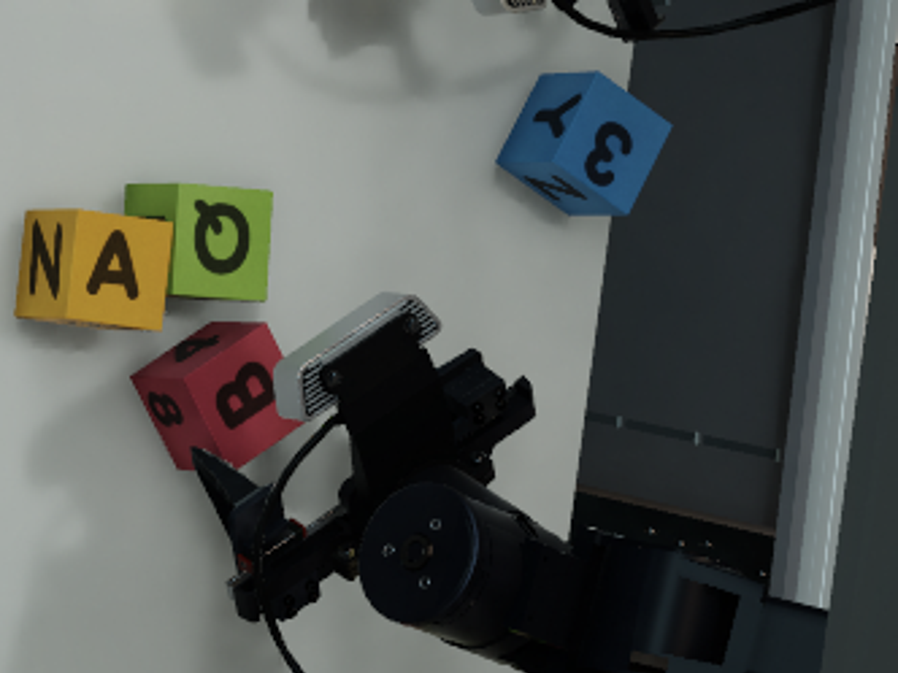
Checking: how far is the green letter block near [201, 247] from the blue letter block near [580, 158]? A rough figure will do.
approximately 0.2 m
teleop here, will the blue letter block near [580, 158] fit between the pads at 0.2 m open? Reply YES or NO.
YES
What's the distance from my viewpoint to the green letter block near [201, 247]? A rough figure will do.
approximately 2.5 m
